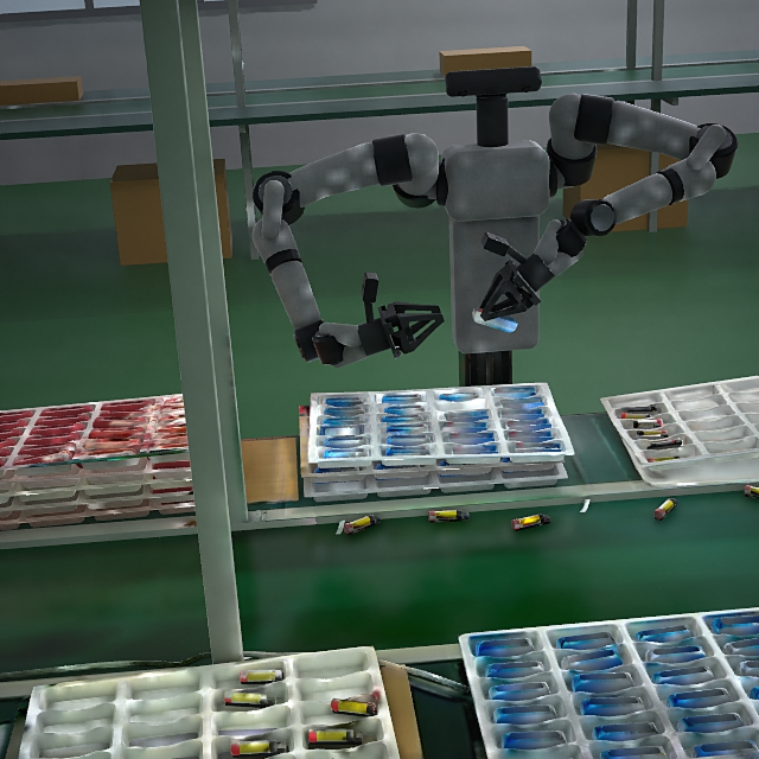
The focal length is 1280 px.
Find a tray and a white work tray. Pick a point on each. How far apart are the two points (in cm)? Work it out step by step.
Tray: pixel (236, 696), depth ≈ 166.9 cm
White work tray: pixel (376, 412), depth ≈ 240.2 cm
Offset in the image plane ≈ 39.7 cm
Depth offset = 240.2 − 166.9 = 73.3 cm
Distance = √(offset in the image plane² + depth offset²) = √(39.7² + 73.3²) = 83.4 cm
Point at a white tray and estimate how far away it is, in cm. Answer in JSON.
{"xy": [707, 425], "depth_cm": 238.3}
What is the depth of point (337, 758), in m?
1.571
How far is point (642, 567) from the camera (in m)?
2.003
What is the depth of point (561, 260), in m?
2.231
